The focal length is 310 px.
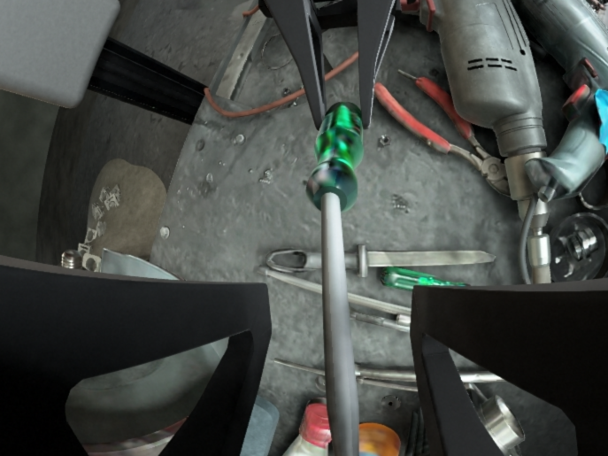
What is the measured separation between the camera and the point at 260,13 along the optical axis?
349 millimetres

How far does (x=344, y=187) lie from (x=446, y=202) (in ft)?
0.666

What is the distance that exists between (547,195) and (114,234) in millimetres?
1861

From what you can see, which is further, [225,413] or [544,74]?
[544,74]

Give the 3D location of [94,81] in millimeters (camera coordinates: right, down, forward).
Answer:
(-382, -236, 425)

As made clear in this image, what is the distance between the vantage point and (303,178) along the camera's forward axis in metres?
0.315

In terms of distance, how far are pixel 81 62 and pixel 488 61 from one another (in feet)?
1.555

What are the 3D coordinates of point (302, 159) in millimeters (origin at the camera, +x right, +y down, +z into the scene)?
(-2, -70, 317)

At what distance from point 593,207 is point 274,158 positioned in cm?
32.1

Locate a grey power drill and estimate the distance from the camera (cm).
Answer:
[577, 50], 15.9 cm

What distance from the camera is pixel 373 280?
0.952 ft

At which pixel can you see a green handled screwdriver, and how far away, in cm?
[335, 153], 11.1 cm

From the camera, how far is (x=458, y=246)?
0.261 metres

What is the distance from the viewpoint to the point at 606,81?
5.86 inches

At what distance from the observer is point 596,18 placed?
14.4 centimetres

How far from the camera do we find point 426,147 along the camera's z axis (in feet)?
0.875

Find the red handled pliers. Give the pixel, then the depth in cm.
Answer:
(502, 186), 23.3 cm

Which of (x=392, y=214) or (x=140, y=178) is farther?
(x=140, y=178)

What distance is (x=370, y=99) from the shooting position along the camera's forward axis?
136mm

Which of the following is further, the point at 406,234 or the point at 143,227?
the point at 143,227
